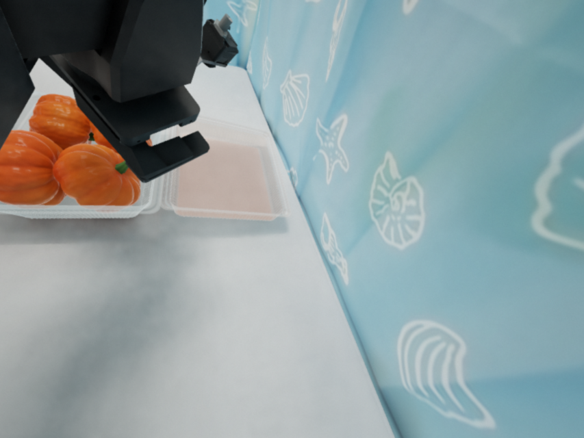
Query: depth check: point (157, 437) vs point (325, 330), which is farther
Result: point (325, 330)
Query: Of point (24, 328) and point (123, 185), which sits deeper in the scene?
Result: point (123, 185)
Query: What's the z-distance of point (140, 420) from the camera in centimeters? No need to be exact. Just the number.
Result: 22
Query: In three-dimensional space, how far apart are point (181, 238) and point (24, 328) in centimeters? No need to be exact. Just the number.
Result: 16
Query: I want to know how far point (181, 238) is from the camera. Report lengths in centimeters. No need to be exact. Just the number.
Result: 34
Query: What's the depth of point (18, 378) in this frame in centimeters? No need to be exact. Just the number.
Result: 22
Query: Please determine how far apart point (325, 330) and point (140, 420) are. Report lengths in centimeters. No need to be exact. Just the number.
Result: 21
